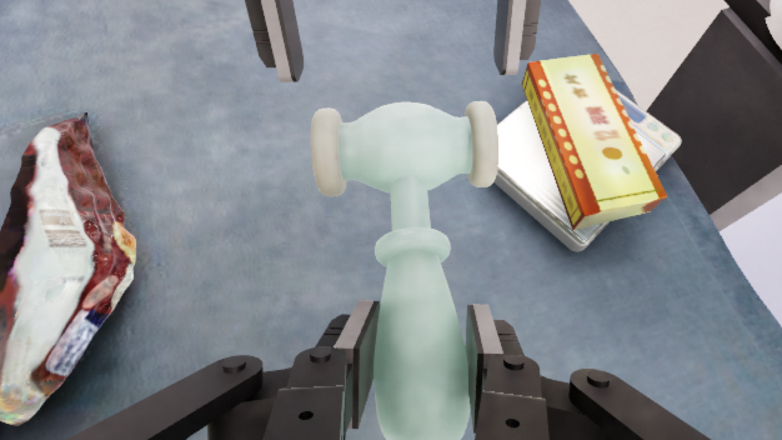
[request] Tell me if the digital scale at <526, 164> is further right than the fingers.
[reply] Yes.
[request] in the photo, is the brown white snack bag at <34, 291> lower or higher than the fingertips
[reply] Higher.
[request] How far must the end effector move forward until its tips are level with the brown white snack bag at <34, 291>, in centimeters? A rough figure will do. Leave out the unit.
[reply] 8
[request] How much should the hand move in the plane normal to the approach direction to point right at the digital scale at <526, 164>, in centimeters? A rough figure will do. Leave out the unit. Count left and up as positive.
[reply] (-6, +4)
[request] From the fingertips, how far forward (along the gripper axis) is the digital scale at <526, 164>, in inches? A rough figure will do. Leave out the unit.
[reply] 7
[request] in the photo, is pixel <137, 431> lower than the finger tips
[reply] Yes.
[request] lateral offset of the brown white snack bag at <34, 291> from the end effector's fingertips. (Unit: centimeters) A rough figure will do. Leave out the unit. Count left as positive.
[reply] +20
